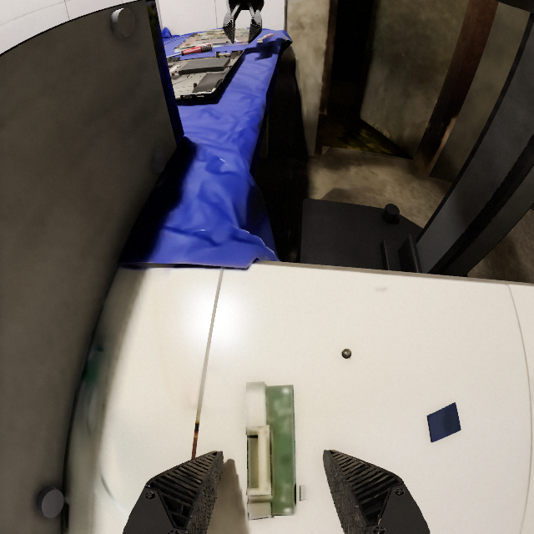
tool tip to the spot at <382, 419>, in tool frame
0.076m right, 0.006m up, 0.018m forward
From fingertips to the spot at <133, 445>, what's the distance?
0.097m
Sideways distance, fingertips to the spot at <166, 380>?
0.074m left
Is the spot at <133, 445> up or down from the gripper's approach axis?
down
